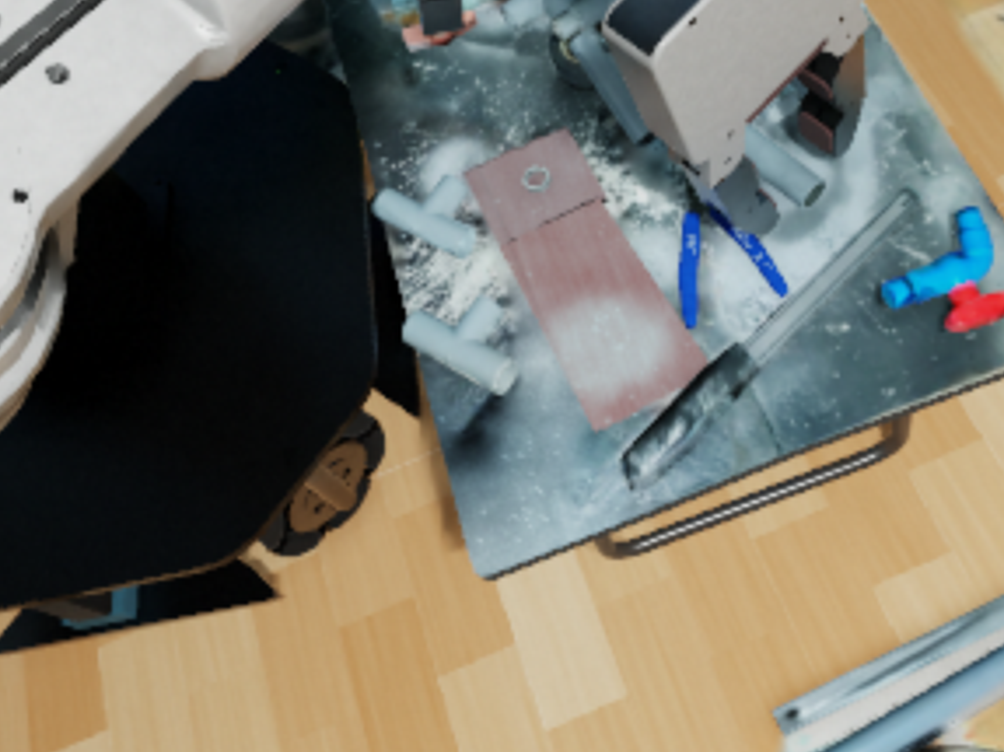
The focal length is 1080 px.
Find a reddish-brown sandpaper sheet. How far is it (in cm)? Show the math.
Pixel: (613, 316)
Edge pixels: (549, 339), (657, 283)
Size in the image = sqrt((657 - 549)^2 + (339 - 283)^2) = 122 px
Real size: about 8.7 cm
Depth = focal length * real size / size in the image = 1080 * 8.7 / 122 = 77.0 cm
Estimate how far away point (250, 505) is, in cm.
79.3
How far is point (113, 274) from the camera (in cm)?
84.7
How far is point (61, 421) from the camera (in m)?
0.859
